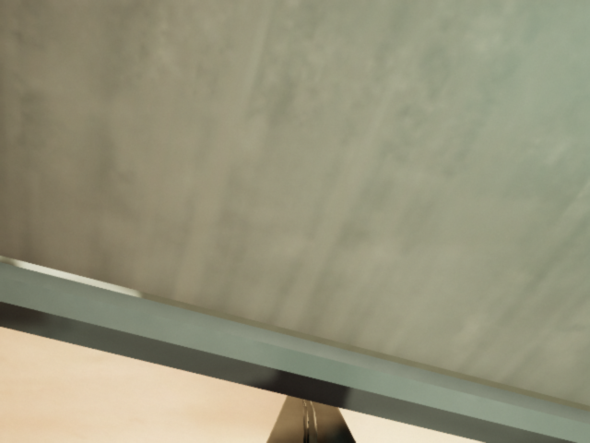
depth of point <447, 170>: 53mm
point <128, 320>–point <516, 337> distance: 47mm
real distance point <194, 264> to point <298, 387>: 28mm
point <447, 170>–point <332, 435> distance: 44mm
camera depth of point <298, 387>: 80mm
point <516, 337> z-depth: 67mm
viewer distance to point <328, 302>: 66mm
